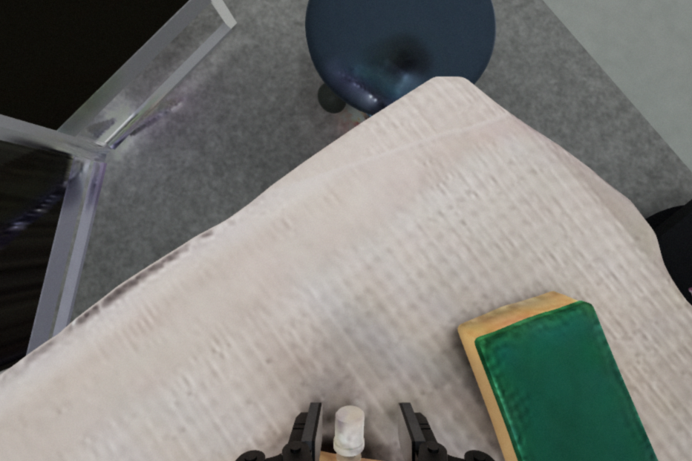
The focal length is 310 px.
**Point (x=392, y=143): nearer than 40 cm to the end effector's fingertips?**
Yes.

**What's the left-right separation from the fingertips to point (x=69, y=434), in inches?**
6.9 in left.

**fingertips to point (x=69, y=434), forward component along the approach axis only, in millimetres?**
12 mm.

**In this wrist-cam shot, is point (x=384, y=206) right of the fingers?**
Yes.

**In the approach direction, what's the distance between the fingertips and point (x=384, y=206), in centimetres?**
1.4 cm.

